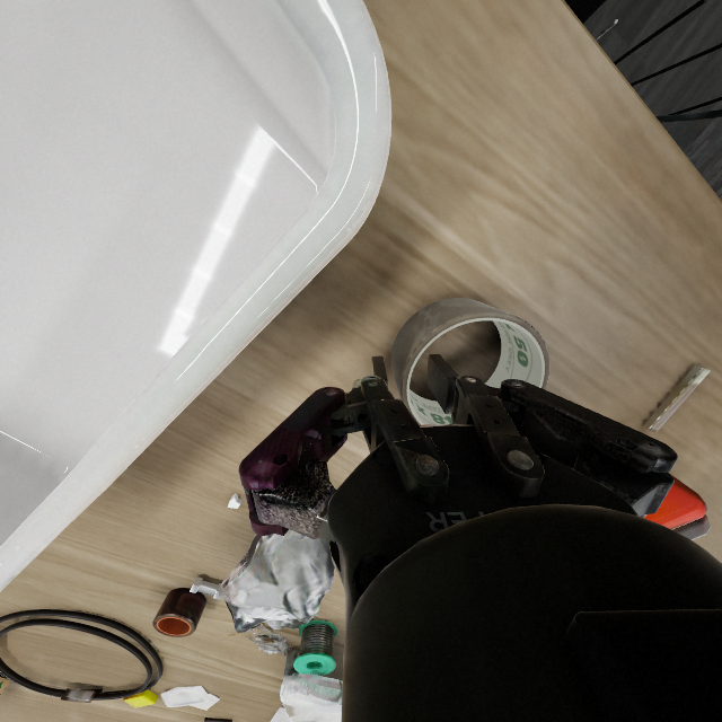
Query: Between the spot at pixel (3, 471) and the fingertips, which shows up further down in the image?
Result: The spot at pixel (3, 471)
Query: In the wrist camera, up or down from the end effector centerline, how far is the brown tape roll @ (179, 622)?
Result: Down 31.0 cm
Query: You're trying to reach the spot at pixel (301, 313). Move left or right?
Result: Left
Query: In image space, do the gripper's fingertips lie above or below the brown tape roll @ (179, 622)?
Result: Above
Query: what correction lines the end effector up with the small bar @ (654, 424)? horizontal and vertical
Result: Right 21.3 cm, down 6.0 cm
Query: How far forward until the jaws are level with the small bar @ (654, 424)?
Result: 1.7 cm
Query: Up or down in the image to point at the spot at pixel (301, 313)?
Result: Up
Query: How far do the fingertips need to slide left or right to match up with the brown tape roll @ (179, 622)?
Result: Left 23.0 cm
